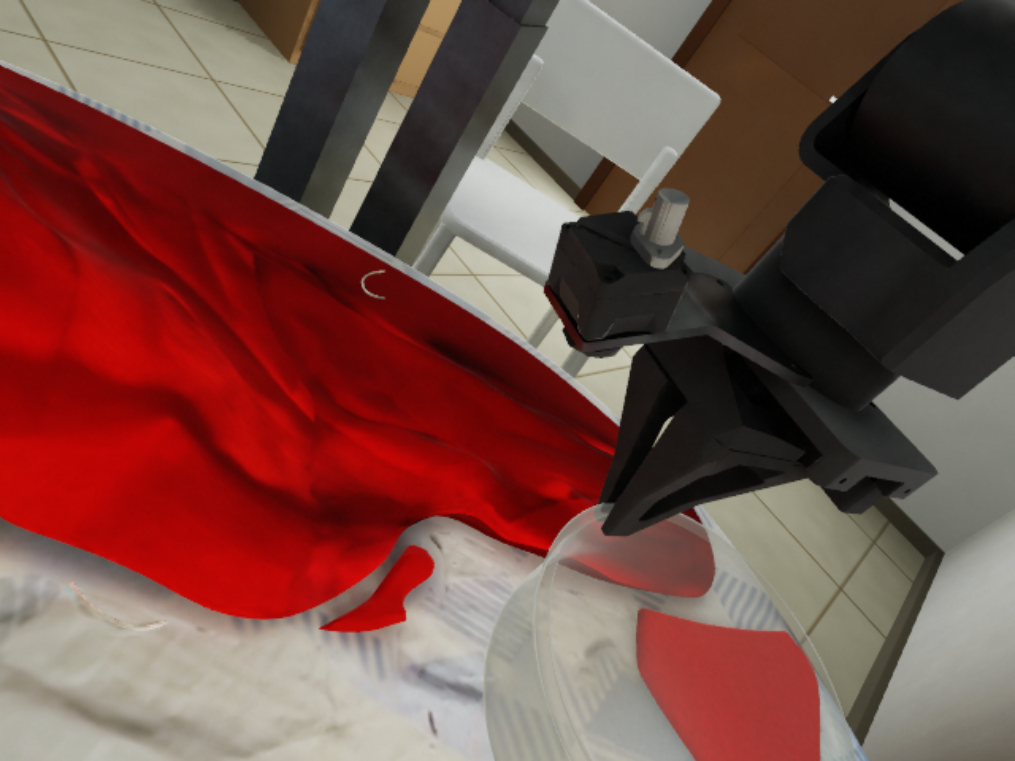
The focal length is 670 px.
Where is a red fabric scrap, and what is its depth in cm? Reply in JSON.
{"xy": [375, 612], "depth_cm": 25.9}
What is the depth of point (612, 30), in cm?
140.4
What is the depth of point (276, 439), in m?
0.281
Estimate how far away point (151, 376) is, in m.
0.243
